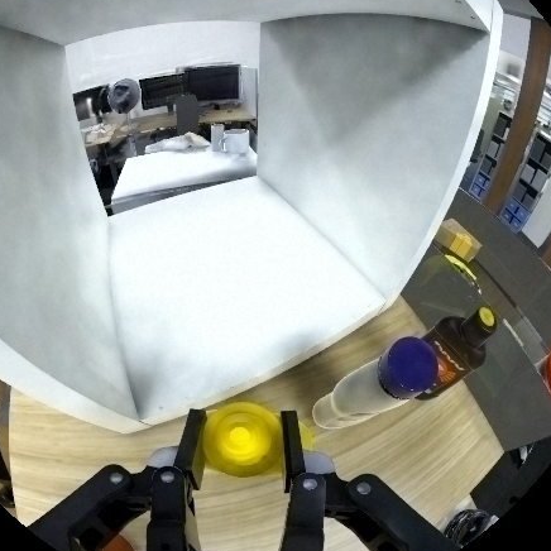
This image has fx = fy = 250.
approach-axis distance from the jaw tips to the white bottle located at (363, 396) - 0.03 m
L/R of the white bottle located at (363, 396) w.r.t. gripper - right
